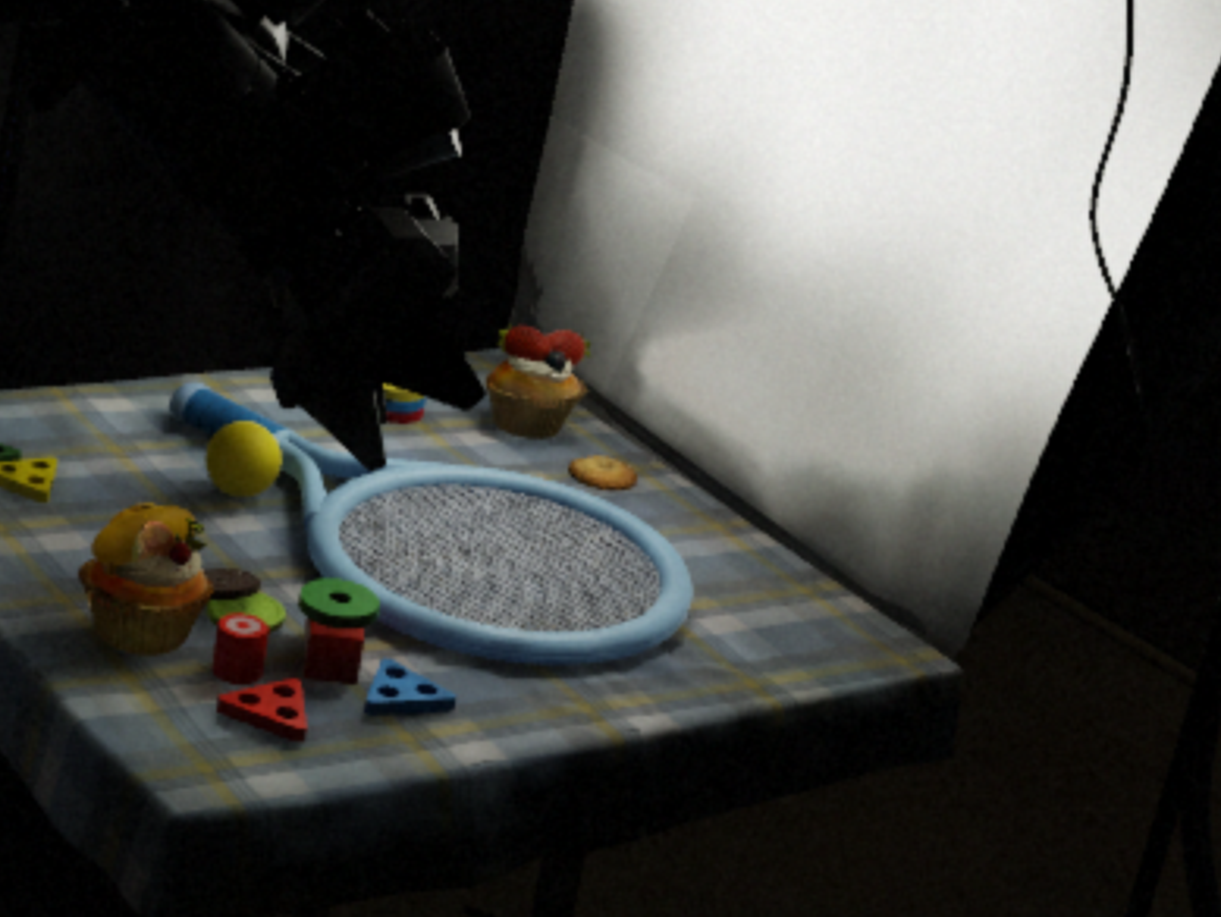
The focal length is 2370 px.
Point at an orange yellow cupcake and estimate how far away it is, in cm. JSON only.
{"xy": [136, 588], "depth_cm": 126.1}
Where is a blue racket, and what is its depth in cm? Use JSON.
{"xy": [491, 645], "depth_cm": 131.4}
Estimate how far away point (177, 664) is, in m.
1.275
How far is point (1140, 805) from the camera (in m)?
2.774
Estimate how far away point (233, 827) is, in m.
1.150
